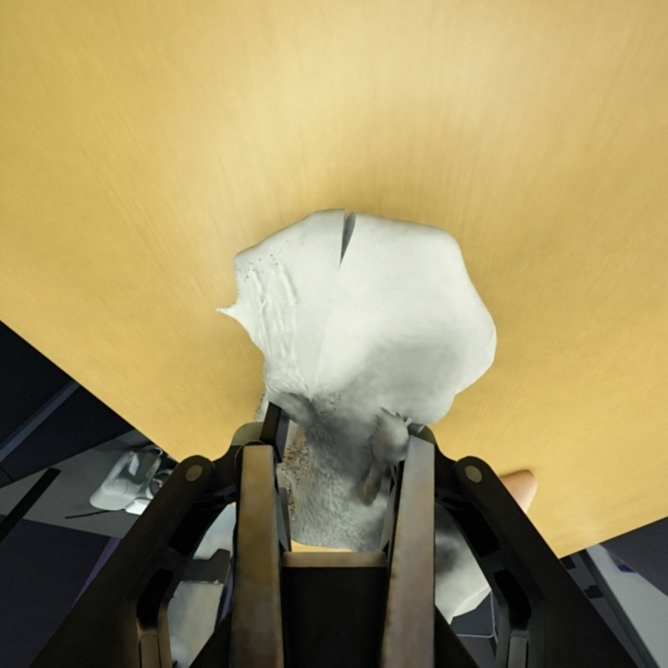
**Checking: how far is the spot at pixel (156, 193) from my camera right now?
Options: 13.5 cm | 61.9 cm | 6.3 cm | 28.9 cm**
13.5 cm

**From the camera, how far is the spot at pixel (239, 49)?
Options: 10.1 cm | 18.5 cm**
10.1 cm

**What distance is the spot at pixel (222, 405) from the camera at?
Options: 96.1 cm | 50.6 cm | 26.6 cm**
26.6 cm

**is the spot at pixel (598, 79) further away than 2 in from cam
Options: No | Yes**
Yes

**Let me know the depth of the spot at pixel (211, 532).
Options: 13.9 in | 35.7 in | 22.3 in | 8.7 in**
22.3 in

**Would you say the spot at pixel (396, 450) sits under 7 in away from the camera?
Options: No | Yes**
Yes

